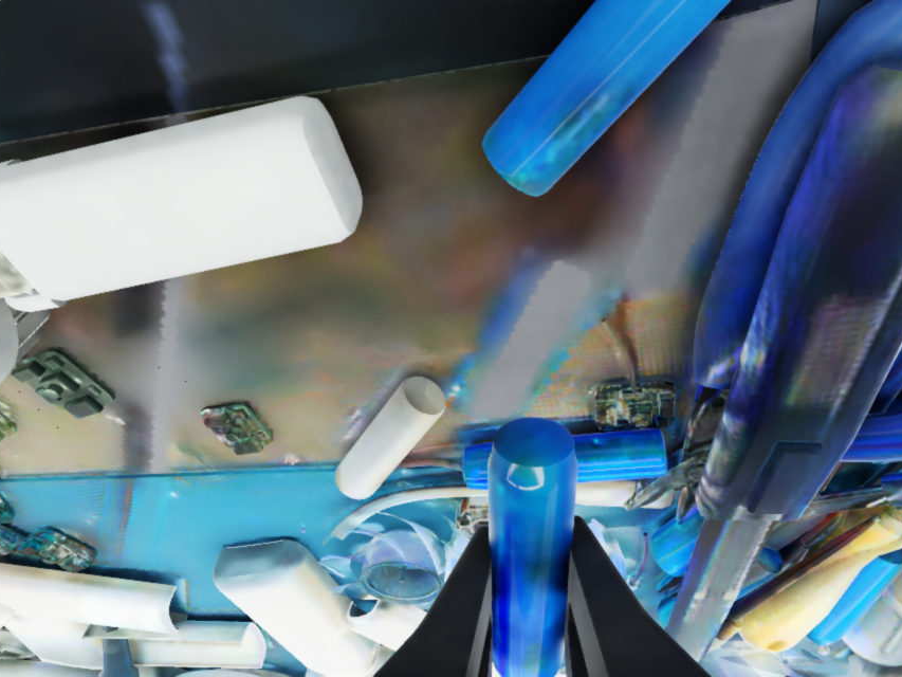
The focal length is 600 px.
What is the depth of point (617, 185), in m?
0.114
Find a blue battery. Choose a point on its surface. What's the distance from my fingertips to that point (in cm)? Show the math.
Where the fingertips would meet: at (528, 545), depth ≈ 11.5 cm
Blue battery: at (532, 592), depth ≈ 9.6 cm
Forward = object depth − fingertip depth = 9.6 − 11.5 = -1.9 cm
Right of the fingertips ≈ 0.0 cm
Down from the fingertips ≈ 0.1 cm
Total distance = √(forward² + right² + down²) = √((-1.9)² + 0.0² + 0.1²) = 1.9 cm
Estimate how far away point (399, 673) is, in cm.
6.9
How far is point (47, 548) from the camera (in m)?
0.191
